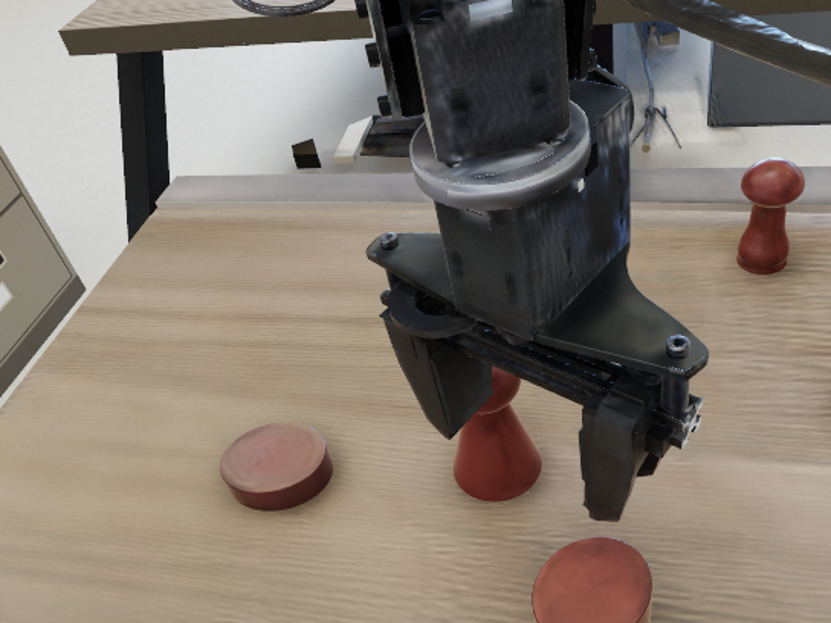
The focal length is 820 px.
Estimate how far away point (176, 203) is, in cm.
54.8
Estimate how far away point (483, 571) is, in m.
0.318
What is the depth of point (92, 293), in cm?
49.5
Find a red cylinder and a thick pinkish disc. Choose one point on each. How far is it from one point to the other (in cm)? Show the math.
Red cylinder: at (582, 597), depth ~ 26.1 cm
Thick pinkish disc: at (271, 478), depth ~ 35.1 cm
Gap across the image ~ 12.1 cm
Depth gap = 35.1 - 26.1 = 9.0 cm
Distance = sqrt(gap across the image**2 + depth gap**2) = sqrt(12.1**2 + 9.0**2) = 15.1 cm
